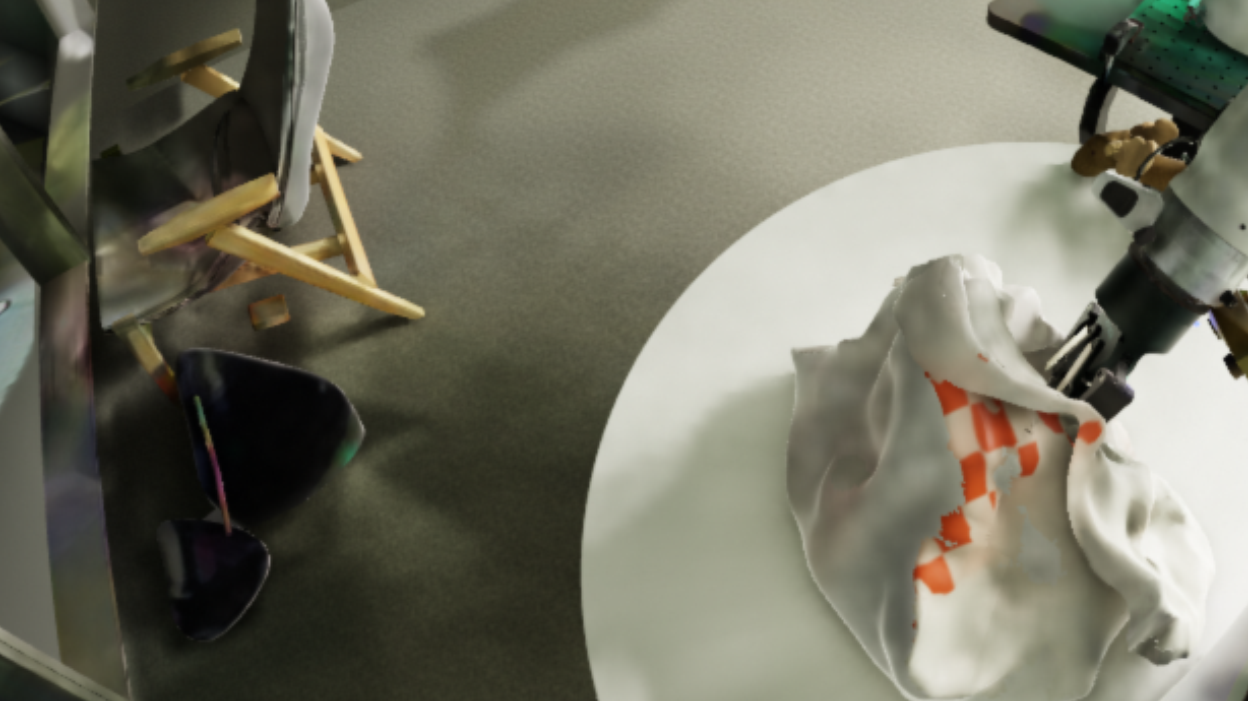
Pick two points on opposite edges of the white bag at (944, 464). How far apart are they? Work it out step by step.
Real size: about 31.1 cm
Edge pixels: (854, 337), (1095, 676)
Size in the image = sqrt((1095 - 854)^2 + (676 - 337)^2) = 416 px
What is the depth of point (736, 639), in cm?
74.3
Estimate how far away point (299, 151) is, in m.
1.885
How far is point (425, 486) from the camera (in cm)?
207.2
